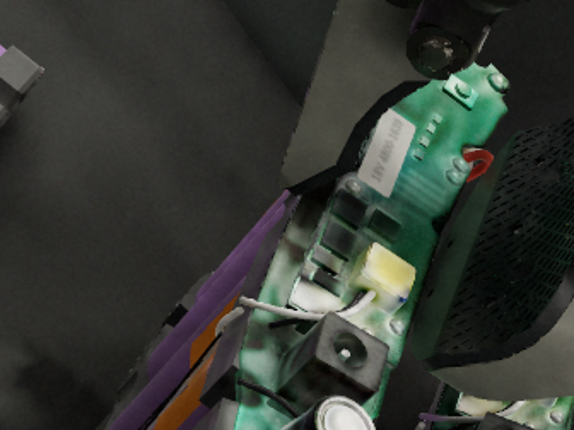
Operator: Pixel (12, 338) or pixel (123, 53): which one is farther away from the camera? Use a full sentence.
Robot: Of pixel (12, 338) and pixel (123, 53), the one farther from the camera is pixel (123, 53).
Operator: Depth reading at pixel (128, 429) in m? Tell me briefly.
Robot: The depth at pixel (128, 429) is 0.300 m.
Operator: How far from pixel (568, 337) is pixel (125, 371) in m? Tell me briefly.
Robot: Going straight from pixel (125, 371) to pixel (568, 337) covers 0.148 m.
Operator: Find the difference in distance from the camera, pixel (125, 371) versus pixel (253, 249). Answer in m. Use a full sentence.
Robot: The depth offset of pixel (125, 371) relative to pixel (253, 249) is 0.066 m.
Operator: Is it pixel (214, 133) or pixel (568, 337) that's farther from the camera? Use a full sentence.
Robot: Of pixel (214, 133) and pixel (568, 337), the more distant from the viewpoint is pixel (214, 133).
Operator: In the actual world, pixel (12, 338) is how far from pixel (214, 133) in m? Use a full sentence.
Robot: A string stretched from pixel (12, 338) to pixel (214, 133) would measure 0.092 m.
